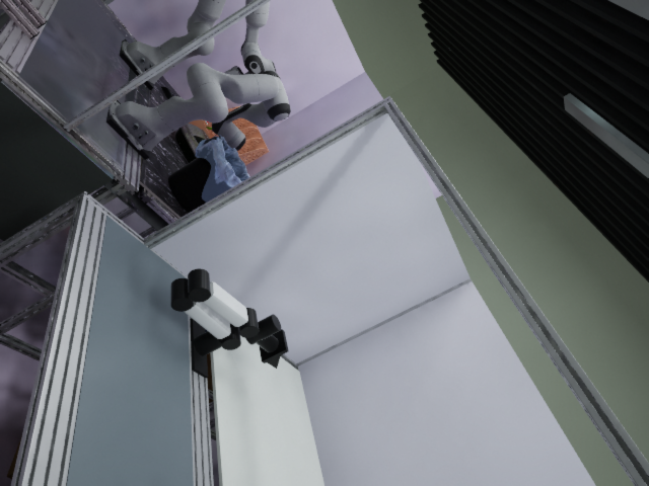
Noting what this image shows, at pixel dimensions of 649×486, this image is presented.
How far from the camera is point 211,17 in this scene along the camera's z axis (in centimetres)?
214.6

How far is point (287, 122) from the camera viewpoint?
116.85 inches

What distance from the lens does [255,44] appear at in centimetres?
241.0

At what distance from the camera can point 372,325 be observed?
2217 millimetres

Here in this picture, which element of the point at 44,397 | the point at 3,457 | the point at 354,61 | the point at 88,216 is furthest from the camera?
the point at 354,61

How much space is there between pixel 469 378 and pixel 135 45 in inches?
82.73

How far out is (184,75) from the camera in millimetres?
2653

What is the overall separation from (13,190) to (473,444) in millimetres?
1860

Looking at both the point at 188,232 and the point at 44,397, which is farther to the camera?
the point at 188,232

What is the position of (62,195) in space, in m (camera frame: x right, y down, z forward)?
(-0.916, -0.165, 1.637)

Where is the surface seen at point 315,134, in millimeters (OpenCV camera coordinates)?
(-51, -641, 2754)

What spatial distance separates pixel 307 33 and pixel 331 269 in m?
1.52

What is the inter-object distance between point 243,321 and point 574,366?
0.95 meters

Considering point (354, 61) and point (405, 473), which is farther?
point (354, 61)

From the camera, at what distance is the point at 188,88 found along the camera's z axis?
2.71 meters

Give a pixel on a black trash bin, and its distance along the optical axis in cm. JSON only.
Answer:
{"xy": [191, 182], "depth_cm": 192.0}

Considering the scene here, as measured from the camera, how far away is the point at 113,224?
1447 mm

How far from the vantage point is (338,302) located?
2.03m
